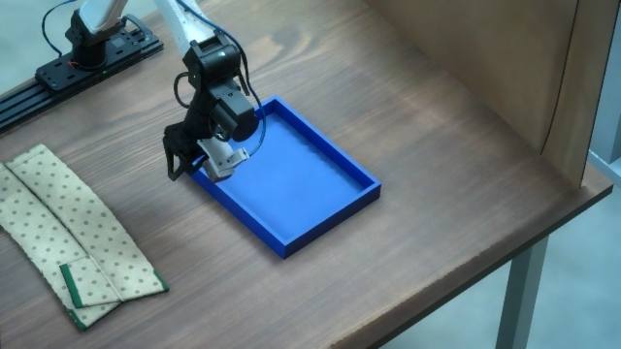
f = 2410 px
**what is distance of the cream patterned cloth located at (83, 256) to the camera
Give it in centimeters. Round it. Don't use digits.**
four hundred seventeen centimetres

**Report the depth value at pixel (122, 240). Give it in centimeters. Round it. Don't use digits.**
four hundred twenty-one centimetres

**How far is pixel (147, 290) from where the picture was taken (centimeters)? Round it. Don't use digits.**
four hundred fourteen centimetres

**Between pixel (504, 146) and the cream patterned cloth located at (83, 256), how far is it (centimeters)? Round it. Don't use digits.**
eighty-one centimetres

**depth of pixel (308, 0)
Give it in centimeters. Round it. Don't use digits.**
four hundred sixty-six centimetres

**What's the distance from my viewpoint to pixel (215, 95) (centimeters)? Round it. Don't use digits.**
four hundred five centimetres

